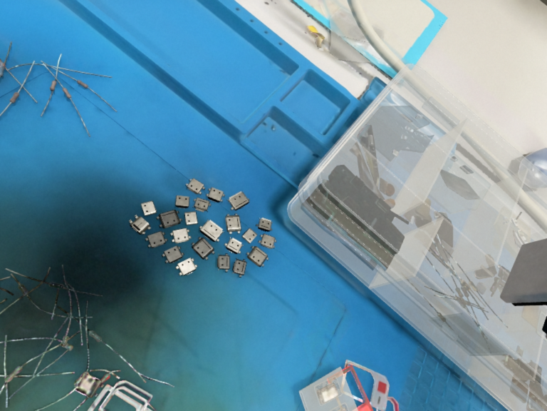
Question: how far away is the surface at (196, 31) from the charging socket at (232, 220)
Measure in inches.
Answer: 5.2

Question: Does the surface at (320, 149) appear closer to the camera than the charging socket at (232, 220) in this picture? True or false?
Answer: false

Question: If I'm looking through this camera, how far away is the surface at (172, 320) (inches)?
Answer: 5.7

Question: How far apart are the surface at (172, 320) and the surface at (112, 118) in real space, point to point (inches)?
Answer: 4.2

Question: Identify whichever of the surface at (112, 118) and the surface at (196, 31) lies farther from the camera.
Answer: surface at (196, 31)

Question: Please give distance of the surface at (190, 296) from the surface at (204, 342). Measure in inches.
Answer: 0.8

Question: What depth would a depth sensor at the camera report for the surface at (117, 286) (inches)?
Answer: 5.6

